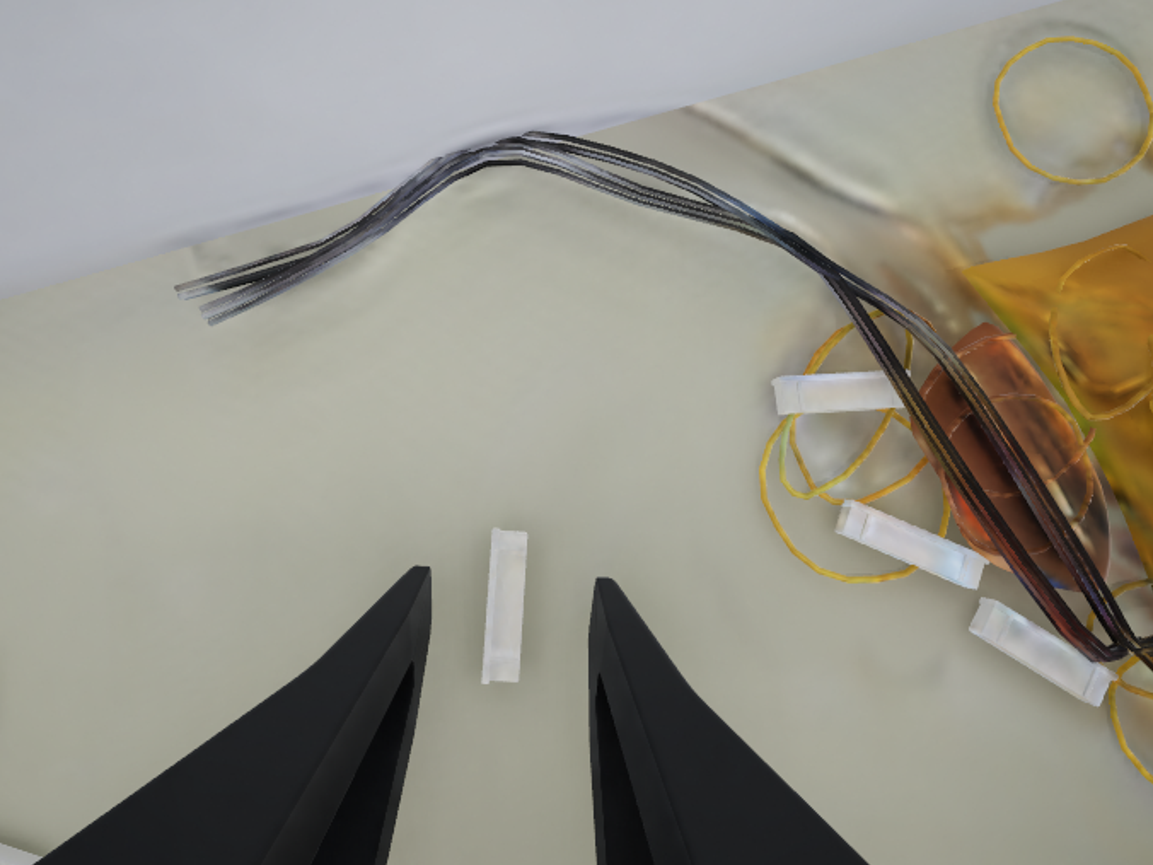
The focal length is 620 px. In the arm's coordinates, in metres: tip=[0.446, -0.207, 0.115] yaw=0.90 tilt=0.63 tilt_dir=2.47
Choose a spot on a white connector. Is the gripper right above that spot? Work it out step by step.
White connector: pixel (498, 626)
Going straight down, the gripper lands at: (514, 580)
Offset right in the picture: about -0.003 m
Offset up in the picture: about -0.010 m
Picture right, in the arm's axes = (cos(yaw), sin(yaw)) = (cos(0.90), sin(0.90)) = (0.622, 0.783)
Picture up, in the arm's axes = (-sin(yaw), cos(yaw)) = (-0.783, 0.622)
Move = offset right * picture right + offset up * picture up = -0.003 * (0.622, 0.783) + (-0.010) * (-0.783, 0.622) = (0.006, -0.009) m
Target = tip + move = (0.446, -0.207) + (0.006, -0.009) = (0.452, -0.216) m
Length of the move = sqrt(0.006^2 + (-0.009)^2) = 0.011 m
Lined up (within 0.02 m)? 0.011 < 0.02, so yes
